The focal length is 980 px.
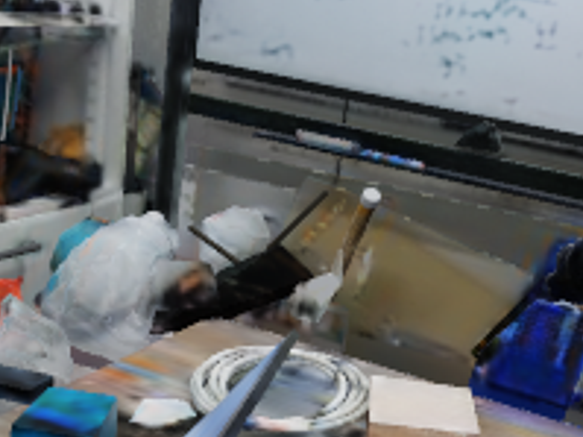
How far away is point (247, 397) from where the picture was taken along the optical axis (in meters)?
0.51

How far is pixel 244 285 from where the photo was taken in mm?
1425

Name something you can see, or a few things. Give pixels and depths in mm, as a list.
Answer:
- blue box (68, 426): 723 mm

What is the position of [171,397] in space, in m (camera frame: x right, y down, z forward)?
(-0.107, 0.160, 0.886)

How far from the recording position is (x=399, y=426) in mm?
803

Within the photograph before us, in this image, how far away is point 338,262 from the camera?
1451mm

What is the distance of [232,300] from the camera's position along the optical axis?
1.39 m

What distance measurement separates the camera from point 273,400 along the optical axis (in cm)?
90.1

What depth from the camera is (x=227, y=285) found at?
1.40 meters

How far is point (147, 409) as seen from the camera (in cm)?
83.1
